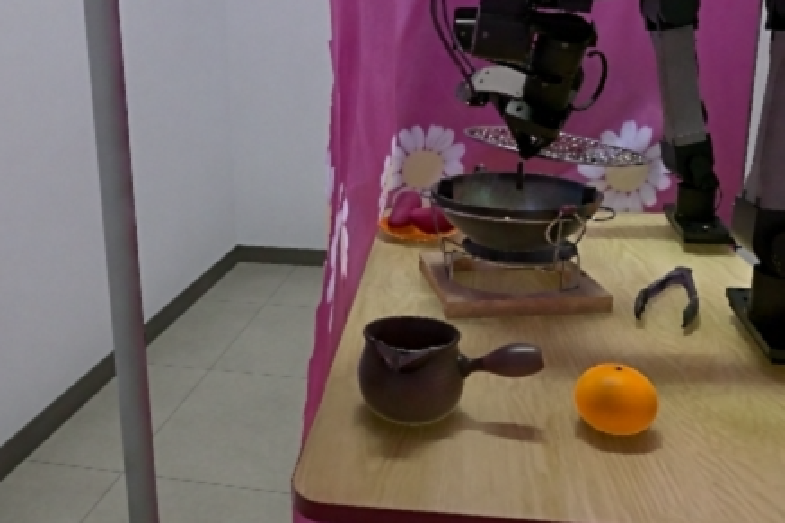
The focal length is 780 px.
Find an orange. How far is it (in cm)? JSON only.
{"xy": [618, 410], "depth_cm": 71.4}
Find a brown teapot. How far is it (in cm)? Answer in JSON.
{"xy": [405, 374], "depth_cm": 74.1}
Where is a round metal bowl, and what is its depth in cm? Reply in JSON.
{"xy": [543, 220], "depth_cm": 98.5}
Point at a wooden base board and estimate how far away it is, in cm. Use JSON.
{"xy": [453, 302], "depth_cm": 102.2}
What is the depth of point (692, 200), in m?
1.33
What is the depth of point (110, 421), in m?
2.25
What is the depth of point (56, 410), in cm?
220.0
